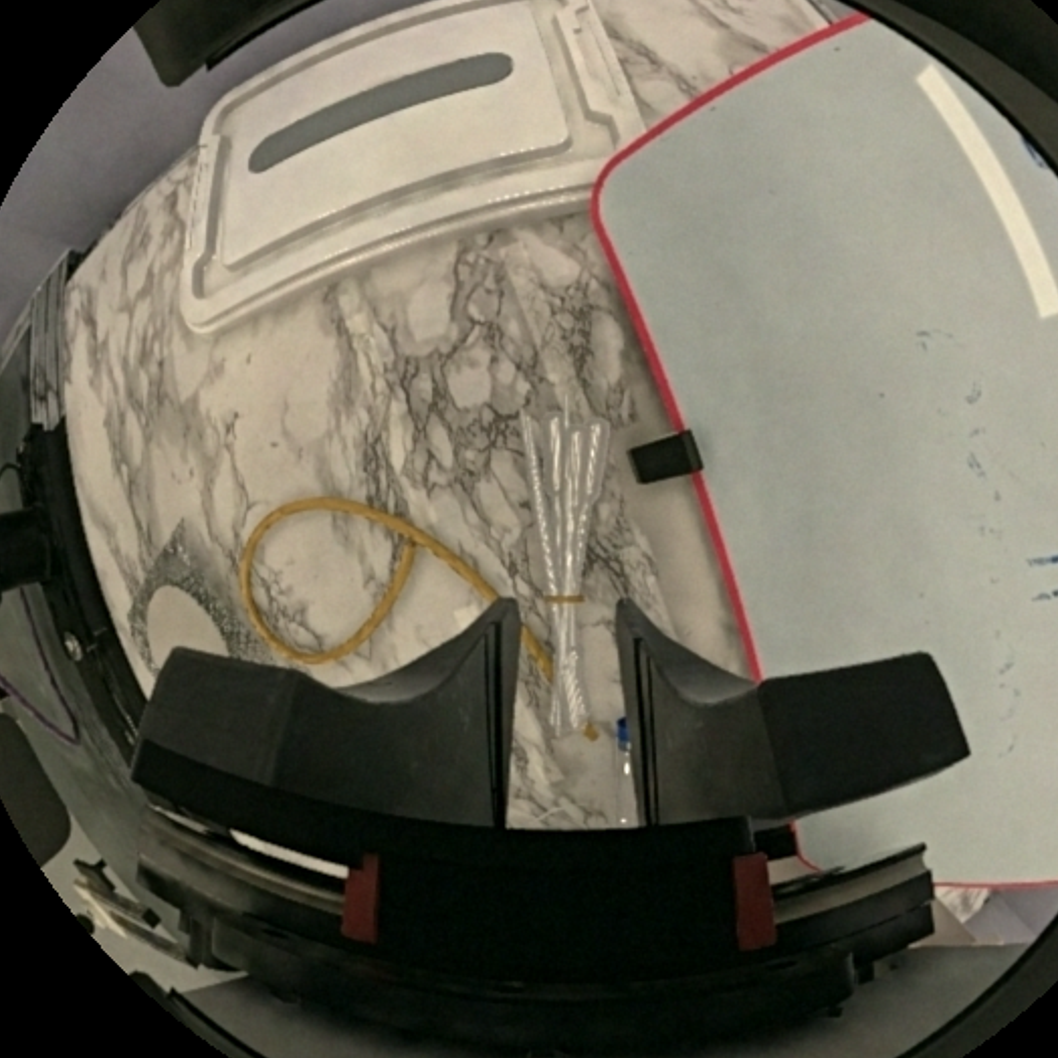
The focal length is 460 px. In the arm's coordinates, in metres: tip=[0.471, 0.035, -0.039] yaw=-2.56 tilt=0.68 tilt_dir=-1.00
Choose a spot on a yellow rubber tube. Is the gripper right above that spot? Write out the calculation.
Yellow rubber tube: pixel (366, 511)
Going straight down, the gripper lands at: (569, 556)
Gap right in the image: about -0.100 m
Gap up in the image: about 0.019 m
Image right, in the arm's axes = (cos(yaw), sin(yaw)) = (cos(-2.56), sin(-2.56)) = (-0.836, -0.549)
Image up, in the arm's axes = (-sin(yaw), cos(yaw)) = (0.549, -0.836)
Move = gap right * image right + gap up * image up = -0.100 * (-0.836, -0.549) + 0.019 * (0.549, -0.836) = (0.094, 0.039) m
Goal = tip + move = (0.471, 0.035) + (0.094, 0.039) = (0.565, 0.074) m
Distance to move = sqrt(0.094^2 + 0.039^2) = 0.102 m
Lined up (within 0.02 m)? 0.102 >= 0.02, so no
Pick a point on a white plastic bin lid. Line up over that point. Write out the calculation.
White plastic bin lid: pixel (368, 176)
Going straight down, the gripper lands at: (569, 556)
Gap right in the image: about -0.104 m
Gap up in the image: about 0.197 m
Image right, in the arm's axes = (cos(yaw), sin(yaw)) = (cos(-2.56), sin(-2.56)) = (-0.836, -0.549)
Image up, in the arm's axes = (-sin(yaw), cos(yaw)) = (0.549, -0.836)
Move = gap right * image right + gap up * image up = -0.104 * (-0.836, -0.549) + 0.197 * (0.549, -0.836) = (0.195, -0.108) m
Goal = tip + move = (0.471, 0.035) + (0.195, -0.108) = (0.666, -0.073) m
Distance to move = sqrt(0.195^2 + (-0.108)^2) = 0.223 m
Lined up to begin with (within 0.02 m)? 0.223 >= 0.02, so no
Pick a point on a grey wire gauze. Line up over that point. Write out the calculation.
Grey wire gauze: pixel (166, 626)
Going straight down, the gripper lands at: (569, 556)
Gap right in the image: about -0.271 m
Gap up in the image: about -0.054 m
Image right, in the arm's axes = (cos(yaw), sin(yaw)) = (cos(-2.56), sin(-2.56)) = (-0.836, -0.549)
Image up, in the arm's axes = (-sin(yaw), cos(yaw)) = (0.549, -0.836)
Move = gap right * image right + gap up * image up = -0.271 * (-0.836, -0.549) + (-0.054) * (0.549, -0.836) = (0.197, 0.194) m
Goal = tip + move = (0.471, 0.035) + (0.197, 0.194) = (0.668, 0.229) m
Distance to move = sqrt(0.197^2 + 0.194^2) = 0.276 m
Lined up to begin with (within 0.02 m)? 0.276 >= 0.02, so no
